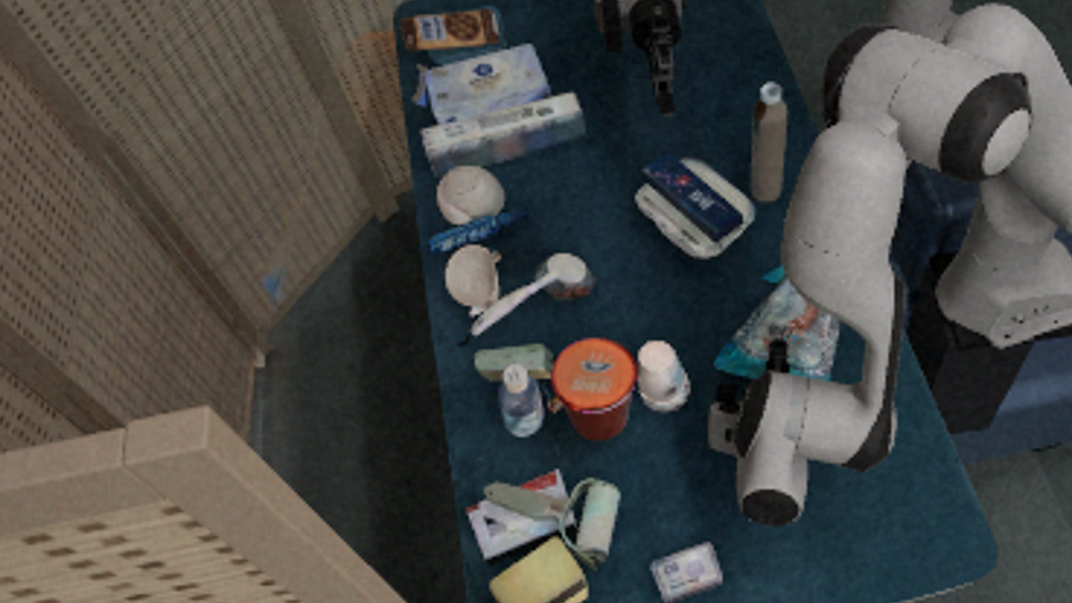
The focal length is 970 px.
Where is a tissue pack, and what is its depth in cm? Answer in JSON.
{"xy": [528, 83], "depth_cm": 166.8}
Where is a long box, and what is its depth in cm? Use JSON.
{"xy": [517, 138], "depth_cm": 167.2}
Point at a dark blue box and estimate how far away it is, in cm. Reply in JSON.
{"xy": [671, 187], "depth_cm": 151.9}
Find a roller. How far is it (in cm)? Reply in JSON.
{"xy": [601, 519], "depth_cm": 131.4}
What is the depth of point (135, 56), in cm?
177.2
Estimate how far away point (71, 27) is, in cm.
164.3
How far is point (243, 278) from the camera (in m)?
2.25
